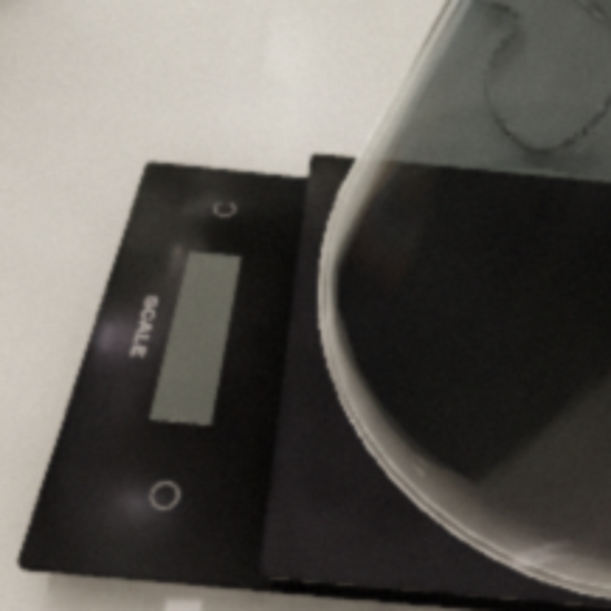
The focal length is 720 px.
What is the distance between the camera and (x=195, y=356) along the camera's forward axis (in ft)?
0.587

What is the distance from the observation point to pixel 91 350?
178 millimetres

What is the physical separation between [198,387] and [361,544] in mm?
55

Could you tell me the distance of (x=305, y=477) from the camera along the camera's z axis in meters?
0.151

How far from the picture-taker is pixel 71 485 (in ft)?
0.521

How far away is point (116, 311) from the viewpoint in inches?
7.30

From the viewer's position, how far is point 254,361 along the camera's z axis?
17.9 centimetres

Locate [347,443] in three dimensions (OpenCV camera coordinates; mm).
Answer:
(9, 29, 156)

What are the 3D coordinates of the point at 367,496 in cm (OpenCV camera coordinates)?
(1.3, 3.8, 14.9)

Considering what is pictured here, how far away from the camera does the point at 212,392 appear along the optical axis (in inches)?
6.82

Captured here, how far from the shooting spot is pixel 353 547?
5.63 inches

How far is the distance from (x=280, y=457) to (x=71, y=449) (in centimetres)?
4.7
